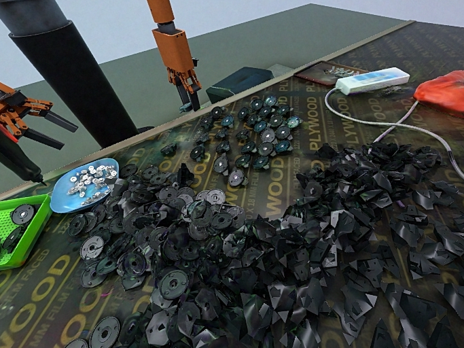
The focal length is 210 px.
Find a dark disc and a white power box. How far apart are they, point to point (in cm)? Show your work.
Dark disc: at (103, 268), depth ≈ 37.2 cm
White power box: at (354, 82), depth ≈ 72.2 cm
Difference in the image plane ≈ 77.5 cm
Depth difference = 72.2 - 37.2 = 35.0 cm
Straight-line distance = √(difference in the image plane² + depth difference²) = √(77.5² + 35.0²) = 85.0 cm
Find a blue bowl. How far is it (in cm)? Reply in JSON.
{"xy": [60, 197], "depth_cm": 48.5}
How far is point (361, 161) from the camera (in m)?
0.477
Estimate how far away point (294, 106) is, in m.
0.698
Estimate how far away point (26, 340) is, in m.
0.322
